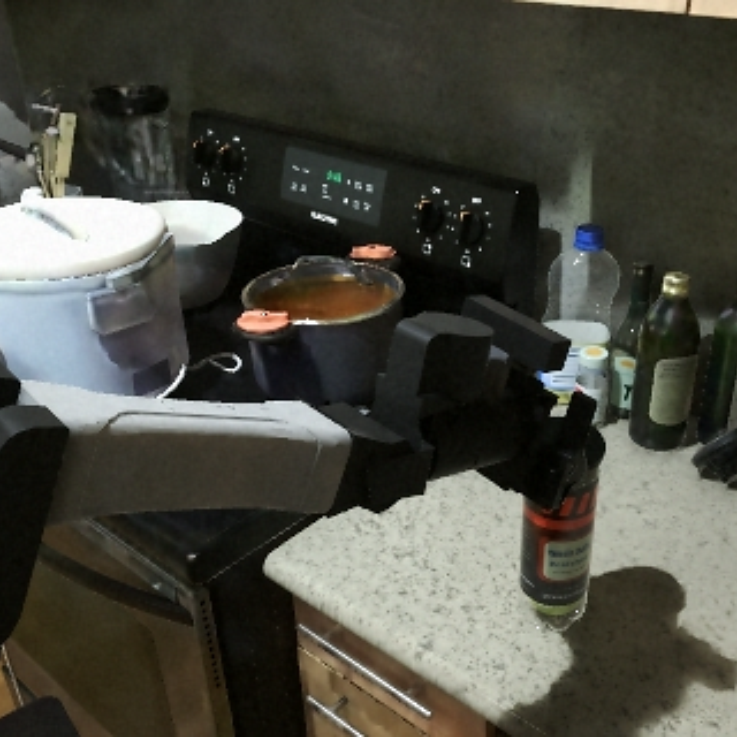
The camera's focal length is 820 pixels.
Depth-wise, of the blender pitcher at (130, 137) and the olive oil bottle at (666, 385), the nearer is the olive oil bottle.
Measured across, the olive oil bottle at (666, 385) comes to 0.08 m.
